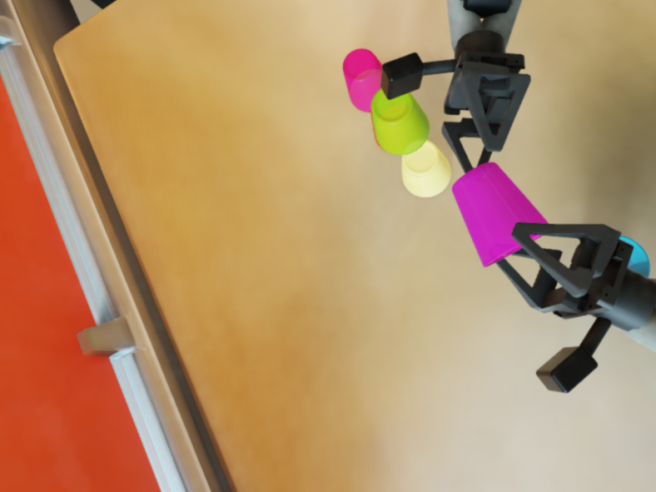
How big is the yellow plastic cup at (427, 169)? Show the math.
Physical size: about 7.5 cm
Opposite edges: (404, 184), (446, 158)
Apparent size = sqrt((446 - 404)^2 + (184 - 158)^2) = 49 px
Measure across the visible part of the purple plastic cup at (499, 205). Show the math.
Physical size: about 6.4 cm
Opposite edges: (468, 232), (518, 189)
Apparent size = sqrt((518 - 468)^2 + (232 - 189)^2) = 66 px
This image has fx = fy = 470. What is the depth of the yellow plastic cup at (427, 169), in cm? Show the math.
Distance = focal length * physical size / apparent size = 470 * 7.5 / 49 = 71.9 cm
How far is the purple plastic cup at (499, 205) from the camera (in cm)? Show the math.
Distance = focal length * physical size / apparent size = 470 * 6.4 / 66 = 45.6 cm
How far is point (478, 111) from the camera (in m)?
0.45
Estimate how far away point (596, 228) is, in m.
0.41
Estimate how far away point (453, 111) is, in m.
0.56
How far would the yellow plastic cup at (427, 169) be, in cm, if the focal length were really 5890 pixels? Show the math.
Distance = focal length * physical size / apparent size = 5890 * 7.5 / 49 = 901.5 cm
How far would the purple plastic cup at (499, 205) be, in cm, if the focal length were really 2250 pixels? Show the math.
Distance = focal length * physical size / apparent size = 2250 * 6.4 / 66 = 218.2 cm
